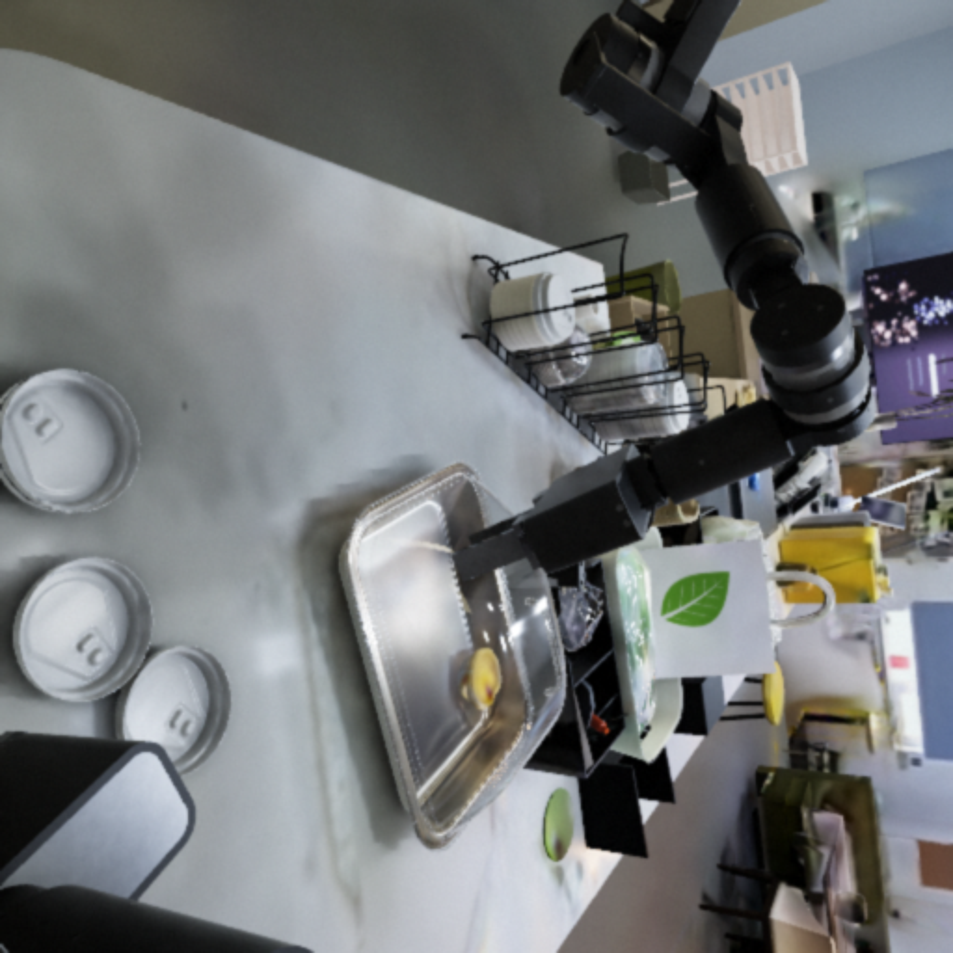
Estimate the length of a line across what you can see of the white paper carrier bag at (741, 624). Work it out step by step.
True size ≈ 20.2 cm
Opposite edges: (734, 541), (746, 673)
Size in pixels = sqrt((746 - 734)^2 + (673 - 541)^2) = 133 px
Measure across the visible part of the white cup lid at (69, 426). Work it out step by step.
True size ≈ 9.3 cm
Opposite edges: (69, 370), (69, 511)
Size in pixels = 511 - 370 = 141 px
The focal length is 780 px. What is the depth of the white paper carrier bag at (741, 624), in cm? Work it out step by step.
Distance from the camera = focal length * true size / size in pixels = 780 * 20.2 / 133 = 118.5 cm
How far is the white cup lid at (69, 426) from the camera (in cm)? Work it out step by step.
Distance from the camera = focal length * true size / size in pixels = 780 * 9.3 / 141 = 51.4 cm
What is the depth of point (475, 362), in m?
1.009
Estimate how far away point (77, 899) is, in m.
0.213
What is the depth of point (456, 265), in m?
0.990
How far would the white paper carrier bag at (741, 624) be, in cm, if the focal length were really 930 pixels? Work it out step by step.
Distance from the camera = focal length * true size / size in pixels = 930 * 20.2 / 133 = 141.2 cm
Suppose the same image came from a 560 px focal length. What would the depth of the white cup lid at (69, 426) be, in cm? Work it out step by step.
Distance from the camera = focal length * true size / size in pixels = 560 * 9.3 / 141 = 36.9 cm
